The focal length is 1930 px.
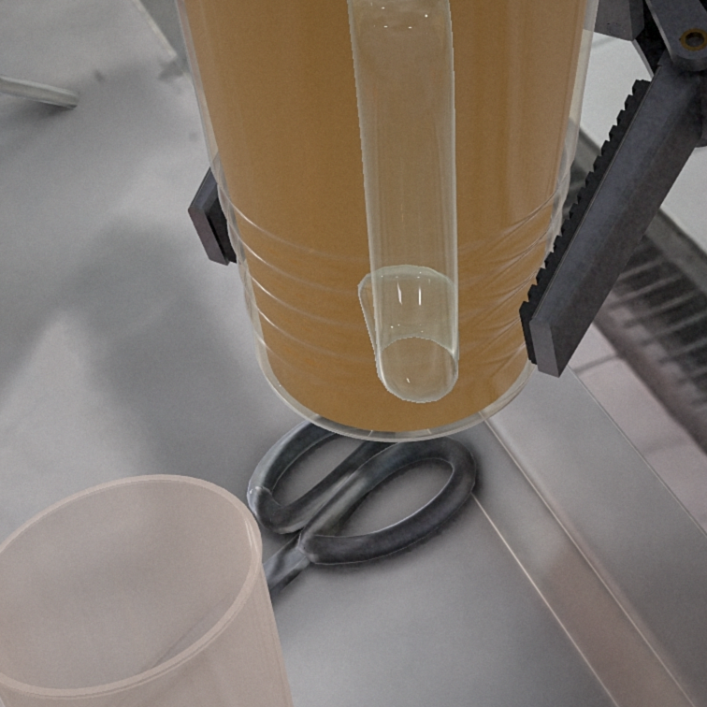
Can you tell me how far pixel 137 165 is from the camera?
37.04 inches

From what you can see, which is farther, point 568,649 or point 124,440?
point 124,440

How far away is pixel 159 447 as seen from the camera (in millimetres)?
773

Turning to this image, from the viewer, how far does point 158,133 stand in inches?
37.82

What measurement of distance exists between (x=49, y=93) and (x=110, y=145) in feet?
0.189

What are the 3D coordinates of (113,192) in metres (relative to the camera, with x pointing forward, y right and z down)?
(0.926, -0.115, -0.077)

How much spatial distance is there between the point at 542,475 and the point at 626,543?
47 mm

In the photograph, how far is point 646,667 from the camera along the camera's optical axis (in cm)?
62.6

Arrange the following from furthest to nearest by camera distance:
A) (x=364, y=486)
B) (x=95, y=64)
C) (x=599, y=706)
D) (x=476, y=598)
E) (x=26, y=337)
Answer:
(x=95, y=64) > (x=26, y=337) > (x=364, y=486) > (x=476, y=598) > (x=599, y=706)

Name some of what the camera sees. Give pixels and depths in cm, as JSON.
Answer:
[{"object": "black handled scissors", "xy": [314, 544], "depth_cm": 70.2}]

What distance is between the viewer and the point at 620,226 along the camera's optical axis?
398 millimetres

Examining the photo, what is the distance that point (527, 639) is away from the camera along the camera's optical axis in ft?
2.162

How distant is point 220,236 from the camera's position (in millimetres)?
420

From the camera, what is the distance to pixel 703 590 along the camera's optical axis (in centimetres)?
64.3

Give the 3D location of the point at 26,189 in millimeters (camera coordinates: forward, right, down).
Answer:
(942, -159, -80)

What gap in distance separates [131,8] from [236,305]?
0.296 m

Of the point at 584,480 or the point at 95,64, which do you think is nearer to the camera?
the point at 584,480

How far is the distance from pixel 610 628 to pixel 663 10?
0.286m
